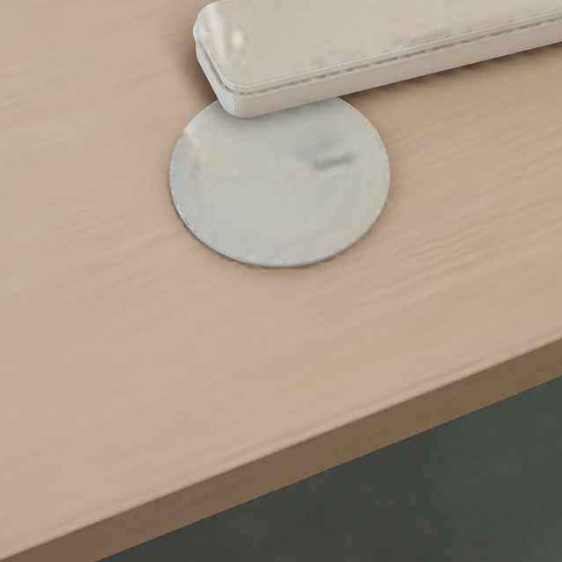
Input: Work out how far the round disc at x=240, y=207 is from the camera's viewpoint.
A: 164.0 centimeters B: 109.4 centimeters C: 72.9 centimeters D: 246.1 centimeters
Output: C: 72.9 centimeters
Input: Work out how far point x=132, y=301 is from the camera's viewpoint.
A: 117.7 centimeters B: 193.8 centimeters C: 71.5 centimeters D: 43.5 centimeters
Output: C: 71.5 centimeters
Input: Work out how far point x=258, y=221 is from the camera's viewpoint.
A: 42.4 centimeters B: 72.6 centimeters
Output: B: 72.6 centimeters
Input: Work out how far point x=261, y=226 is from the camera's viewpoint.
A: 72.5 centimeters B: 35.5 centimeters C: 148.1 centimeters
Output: A: 72.5 centimeters
